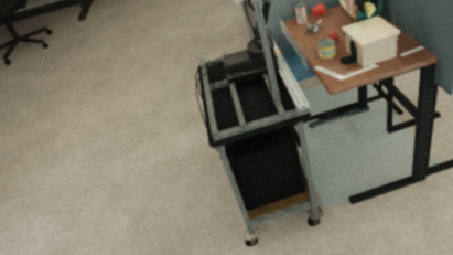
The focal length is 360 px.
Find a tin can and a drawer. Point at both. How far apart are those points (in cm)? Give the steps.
Tin can: pixel (326, 49), depth ≈ 133.2 cm
Drawer: pixel (371, 31), depth ≈ 125.7 cm
Offset across the image ≈ 15.3 cm
Depth offset = 133.2 - 125.7 = 7.5 cm
Straight-line distance = √(offset across the image² + depth offset²) = √(15.3² + 7.5²) = 17.0 cm
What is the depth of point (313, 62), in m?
1.36
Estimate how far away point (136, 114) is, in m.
2.47
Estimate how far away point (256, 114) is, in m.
1.24
